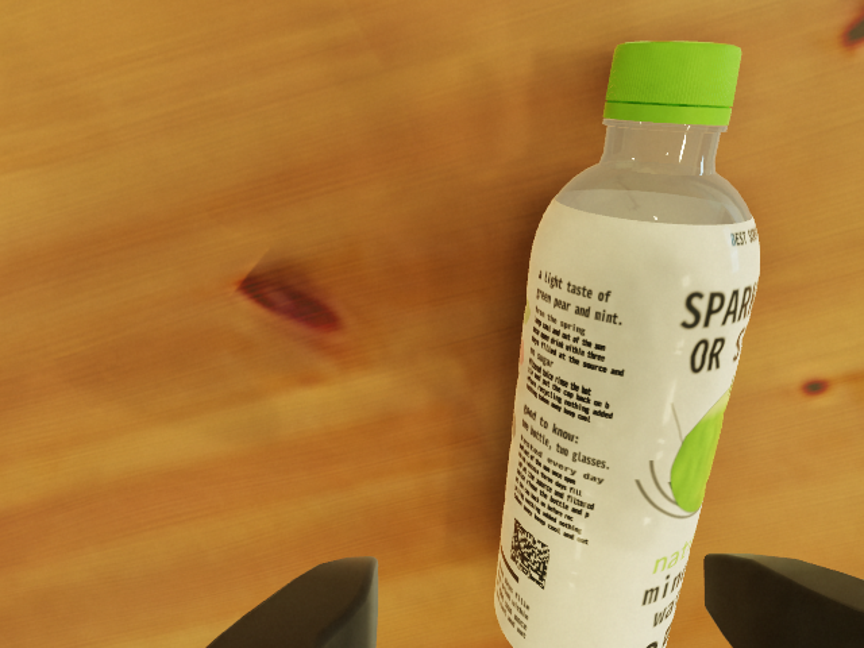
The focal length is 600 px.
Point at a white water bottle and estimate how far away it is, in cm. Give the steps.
Pixel: (583, 442)
Endpoints: (518, 376), (728, 398)
Size in the image = √((728 - 518)² + (398 - 376)²) = 211 px
Actual size ≈ 5.7 cm
Depth = focal length × actual size / size in the image = 600 × 5.7 / 211 = 16.2 cm
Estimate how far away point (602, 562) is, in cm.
17.2
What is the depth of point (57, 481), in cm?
22.7
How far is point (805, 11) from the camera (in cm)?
17.5
